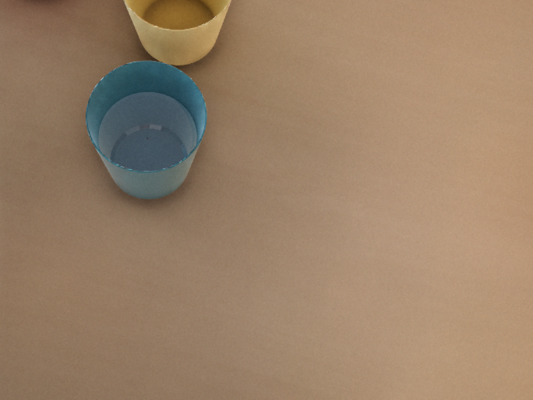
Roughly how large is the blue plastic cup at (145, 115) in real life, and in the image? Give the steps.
Real span ~ 8.8 cm
Opposite edges: (117, 67), (183, 181)
Apparent span = sqrt((183 - 117)**2 + (181 - 67)**2) = 132 px
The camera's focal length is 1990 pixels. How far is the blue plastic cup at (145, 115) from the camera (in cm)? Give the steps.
Distance = focal length * real span / apparent span = 1990 * 8.8 / 132 = 132.7 cm
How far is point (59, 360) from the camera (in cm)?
127.3
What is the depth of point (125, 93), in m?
1.285
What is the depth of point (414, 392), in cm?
127.8
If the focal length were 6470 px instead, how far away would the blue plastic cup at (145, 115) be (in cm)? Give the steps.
Distance = focal length * real span / apparent span = 6470 * 8.8 / 132 = 431.3 cm
